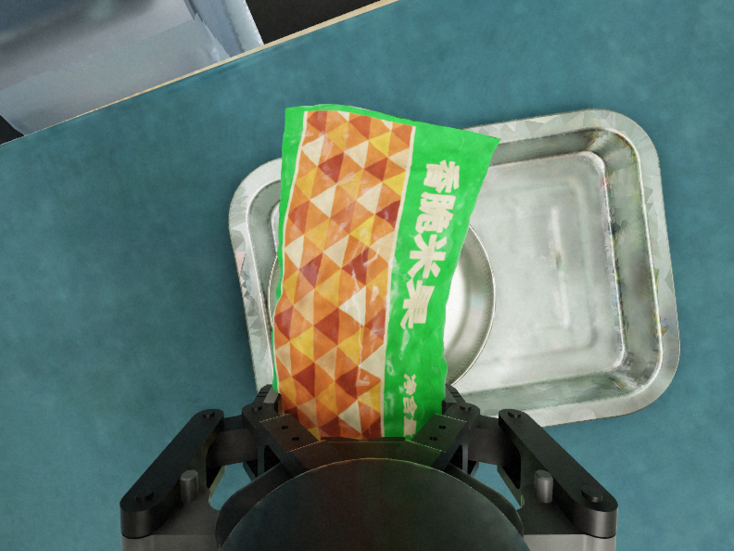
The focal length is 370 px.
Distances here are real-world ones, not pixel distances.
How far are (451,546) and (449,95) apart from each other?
23.4 centimetres

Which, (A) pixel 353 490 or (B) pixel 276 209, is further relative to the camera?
(B) pixel 276 209

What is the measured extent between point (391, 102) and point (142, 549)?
236 mm

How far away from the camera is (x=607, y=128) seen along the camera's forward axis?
22.1 centimetres

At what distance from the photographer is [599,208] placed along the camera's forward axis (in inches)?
9.55

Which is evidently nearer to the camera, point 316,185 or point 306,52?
point 316,185

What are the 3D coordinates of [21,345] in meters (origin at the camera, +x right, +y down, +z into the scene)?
(-0.225, 0.045, 0.233)

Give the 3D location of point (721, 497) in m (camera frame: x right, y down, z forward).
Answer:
(0.235, 0.147, 0.269)

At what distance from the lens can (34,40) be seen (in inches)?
13.71

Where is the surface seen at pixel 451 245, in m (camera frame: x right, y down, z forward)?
(0.037, -0.014, 0.165)

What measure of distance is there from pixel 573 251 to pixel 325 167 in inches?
6.74

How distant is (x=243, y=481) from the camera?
250 mm

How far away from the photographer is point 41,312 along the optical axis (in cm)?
23.2

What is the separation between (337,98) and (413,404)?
7.15 inches

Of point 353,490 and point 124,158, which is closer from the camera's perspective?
point 353,490

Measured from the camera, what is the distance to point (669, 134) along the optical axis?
242 mm

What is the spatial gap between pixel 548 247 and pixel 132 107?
0.903ft

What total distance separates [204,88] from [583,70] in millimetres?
235

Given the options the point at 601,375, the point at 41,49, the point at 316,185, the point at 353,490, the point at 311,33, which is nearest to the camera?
the point at 353,490

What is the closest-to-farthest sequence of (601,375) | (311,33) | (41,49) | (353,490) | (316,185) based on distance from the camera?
(353,490)
(316,185)
(311,33)
(601,375)
(41,49)

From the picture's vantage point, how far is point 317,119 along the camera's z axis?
173mm

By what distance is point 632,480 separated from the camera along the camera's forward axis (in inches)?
10.40

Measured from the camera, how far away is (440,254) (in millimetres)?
162
